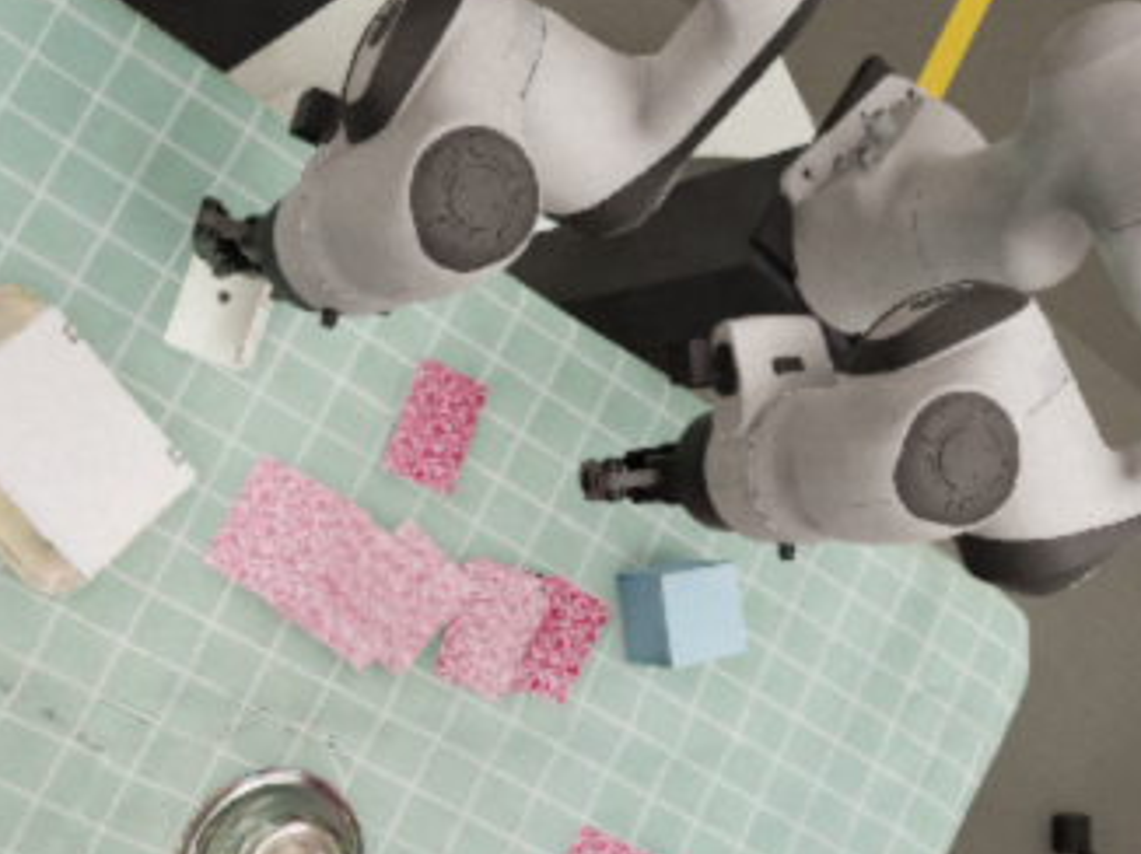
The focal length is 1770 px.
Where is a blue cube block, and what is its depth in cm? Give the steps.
Location: (677, 621)
Edges: (619, 621), (741, 606)
Size in pixels = sqrt((741 - 619)^2 + (621 - 606)^2) = 123 px
Physical size ≈ 9.6 cm
Depth = focal length * physical size / size in pixels = 1770 * 9.6 / 123 = 138.1 cm
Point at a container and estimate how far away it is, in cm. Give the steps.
Location: (50, 390)
Edges: (6, 493), (125, 390)
Size in pixels = sqrt((125 - 6)^2 + (493 - 390)^2) = 157 px
Physical size ≈ 9.7 cm
Depth = focal length * physical size / size in pixels = 1770 * 9.7 / 157 = 109.4 cm
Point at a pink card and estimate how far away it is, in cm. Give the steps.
Location: (432, 421)
Edges: (415, 482), (456, 371)
Size in pixels = sqrt((456 - 415)^2 + (482 - 371)^2) = 118 px
Physical size ≈ 8.8 cm
Depth = focal length * physical size / size in pixels = 1770 * 8.8 / 118 = 132.0 cm
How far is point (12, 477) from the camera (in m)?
1.08
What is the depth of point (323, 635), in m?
1.24
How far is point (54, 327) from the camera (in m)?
1.09
